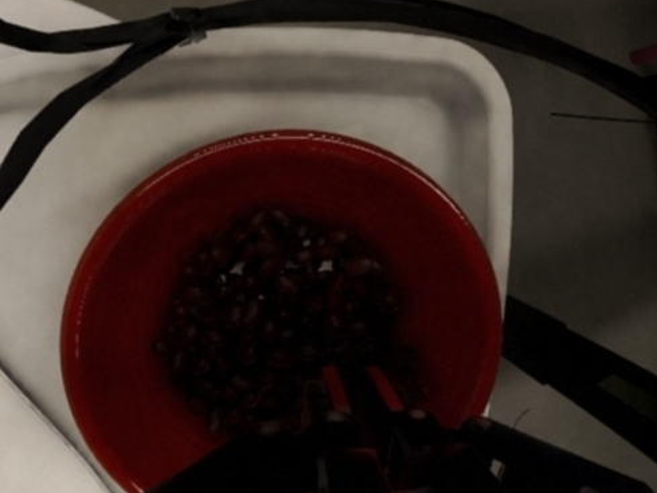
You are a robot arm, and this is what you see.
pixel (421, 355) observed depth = 191 mm
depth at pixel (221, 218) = 172 mm
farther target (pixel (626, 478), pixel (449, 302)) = pixel (449, 302)
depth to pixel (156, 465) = 156 mm
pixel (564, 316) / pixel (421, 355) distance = 1083 mm
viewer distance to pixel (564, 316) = 1092 mm
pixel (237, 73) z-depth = 175 mm
